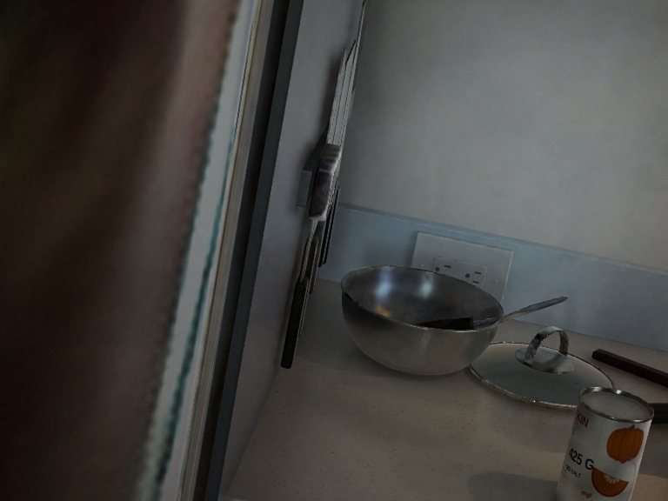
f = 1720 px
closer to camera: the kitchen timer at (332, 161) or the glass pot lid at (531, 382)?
That's the kitchen timer.
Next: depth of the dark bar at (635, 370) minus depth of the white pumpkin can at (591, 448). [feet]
By about 1.3 ft.
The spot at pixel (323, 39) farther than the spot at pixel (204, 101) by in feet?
Just about 1.1 ft.
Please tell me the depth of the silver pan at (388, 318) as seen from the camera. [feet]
That's 6.3 ft.
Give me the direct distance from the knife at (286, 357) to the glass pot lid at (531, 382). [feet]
Estimated: 1.0 ft.
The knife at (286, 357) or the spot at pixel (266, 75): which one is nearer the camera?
Should be the spot at pixel (266, 75).
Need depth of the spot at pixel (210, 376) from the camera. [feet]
The camera is 4.6 ft from the spot at pixel (210, 376).
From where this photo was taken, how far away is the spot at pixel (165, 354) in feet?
Its depth is about 4.4 ft.
